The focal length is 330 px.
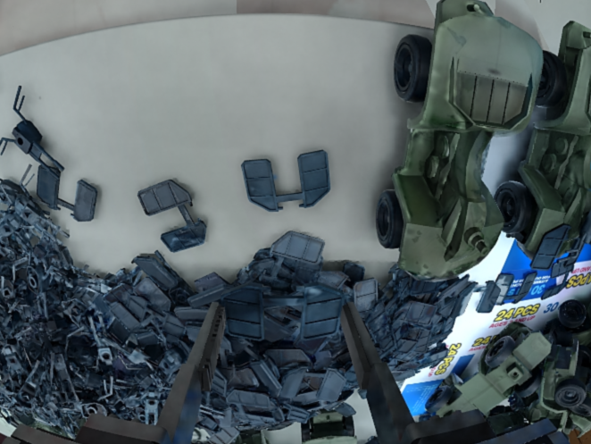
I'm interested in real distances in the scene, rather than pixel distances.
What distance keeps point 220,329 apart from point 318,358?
0.177 metres

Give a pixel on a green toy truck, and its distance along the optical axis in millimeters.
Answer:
[498, 374], 342 millimeters

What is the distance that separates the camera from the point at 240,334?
180 millimetres

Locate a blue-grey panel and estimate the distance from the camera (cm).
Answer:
(251, 312), 16.9 cm

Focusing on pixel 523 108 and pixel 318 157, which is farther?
pixel 318 157

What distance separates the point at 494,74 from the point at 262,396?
30.8 centimetres

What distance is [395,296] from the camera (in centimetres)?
28.5

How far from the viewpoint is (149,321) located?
29.0 centimetres

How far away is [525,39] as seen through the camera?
136mm

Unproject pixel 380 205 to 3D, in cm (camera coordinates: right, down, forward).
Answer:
(6.7, -1.3, 25.4)

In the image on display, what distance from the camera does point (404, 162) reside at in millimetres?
222

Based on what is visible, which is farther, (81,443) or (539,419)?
(539,419)

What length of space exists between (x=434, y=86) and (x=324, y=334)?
0.150 metres

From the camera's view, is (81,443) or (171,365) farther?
(171,365)

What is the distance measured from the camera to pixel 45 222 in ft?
0.814

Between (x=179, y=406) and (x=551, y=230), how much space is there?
10.42 inches

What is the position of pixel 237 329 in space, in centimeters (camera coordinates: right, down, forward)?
(-3.3, 6.1, 17.9)

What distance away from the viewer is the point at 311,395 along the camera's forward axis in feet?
1.021

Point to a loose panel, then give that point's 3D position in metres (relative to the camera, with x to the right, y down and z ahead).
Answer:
(157,201), at (-0.111, -0.016, 0.250)

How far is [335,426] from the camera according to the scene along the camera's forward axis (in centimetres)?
41.6
